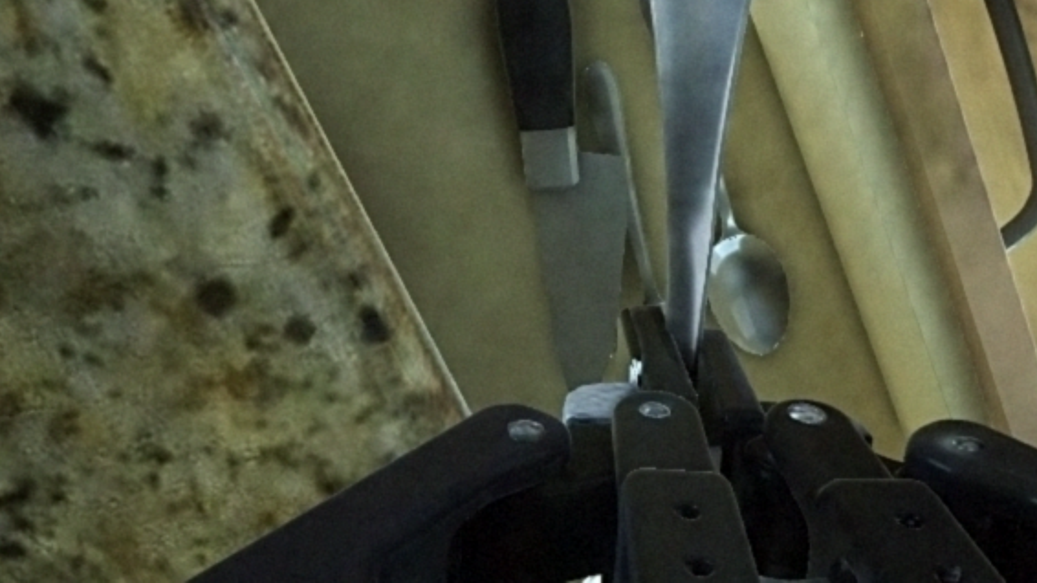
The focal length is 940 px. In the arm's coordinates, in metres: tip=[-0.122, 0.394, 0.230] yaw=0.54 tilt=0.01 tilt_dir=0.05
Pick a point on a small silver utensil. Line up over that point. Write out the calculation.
Small silver utensil: at (598, 74)
Where the gripper would land: (588, 129)
Gap right in the image ≈ 0.002 m
Gap up in the image ≈ 0.022 m
Image right, in the arm's axes = (cos(yaw), sin(yaw)) = (cos(0.54), sin(0.54)) = (0.858, 0.514)
Image up, in the arm's axes = (-sin(yaw), cos(yaw)) = (-0.514, 0.858)
Move = gap right · image right + gap up · image up = 0.002 · (0.858, 0.514) + 0.022 · (-0.514, 0.858) = (-0.010, 0.020) m
New position = tip + move = (-0.122, 0.394) + (-0.010, 0.020) = (-0.132, 0.414) m
Distance to move = √((-0.010)² + 0.020²) = 0.022 m
Already lined up (within 0.02 m)? 0.022 ≥ 0.02, so no
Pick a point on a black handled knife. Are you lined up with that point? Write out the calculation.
Black handled knife: at (543, 87)
Where the gripper would land: (588, 129)
Gap right in the image ≈ -0.019 m
Gap up in the image ≈ 0.019 m
Image right, in the arm's axes = (cos(yaw), sin(yaw)) = (cos(0.54), sin(0.54)) = (0.858, 0.514)
Image up, in the arm's axes = (-sin(yaw), cos(yaw)) = (-0.514, 0.858)
Move = gap right · image right + gap up · image up = -0.019 · (0.858, 0.514) + 0.019 · (-0.514, 0.858) = (-0.026, 0.007) m
New position = tip + move = (-0.122, 0.394) + (-0.026, 0.007) = (-0.148, 0.401) m
Distance to move = √((-0.026)² + 0.007²) = 0.027 m
Lined up (within 0.02 m)? 0.027 ≥ 0.02, so no
